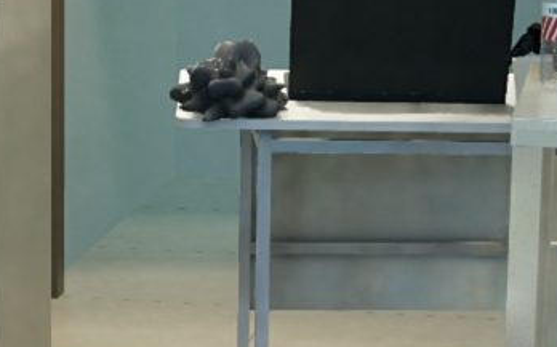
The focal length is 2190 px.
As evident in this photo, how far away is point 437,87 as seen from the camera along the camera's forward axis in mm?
3592

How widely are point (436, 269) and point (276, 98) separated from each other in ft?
2.308

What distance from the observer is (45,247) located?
13.619ft

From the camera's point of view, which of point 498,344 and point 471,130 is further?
point 498,344

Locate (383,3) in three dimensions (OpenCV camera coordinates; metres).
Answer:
(0.168, -0.272, 3.515)

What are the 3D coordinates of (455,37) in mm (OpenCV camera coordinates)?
(286, -220, 3548)

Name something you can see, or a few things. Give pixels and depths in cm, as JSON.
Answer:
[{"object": "desk", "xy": [370, 234], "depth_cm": 400.5}, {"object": "laptop", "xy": [335, 37], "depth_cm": 354.3}]

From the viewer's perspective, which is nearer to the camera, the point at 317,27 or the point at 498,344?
the point at 317,27

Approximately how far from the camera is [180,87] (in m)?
3.485

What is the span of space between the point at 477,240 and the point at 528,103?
1.098 m

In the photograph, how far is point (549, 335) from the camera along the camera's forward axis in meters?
4.615

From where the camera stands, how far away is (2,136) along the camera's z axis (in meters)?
3.815

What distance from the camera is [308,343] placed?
16.546 feet

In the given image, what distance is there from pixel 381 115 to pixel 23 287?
0.880 metres

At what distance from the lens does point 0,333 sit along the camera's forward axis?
3859 mm

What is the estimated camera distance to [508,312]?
2.856 m

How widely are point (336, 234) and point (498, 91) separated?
535 millimetres
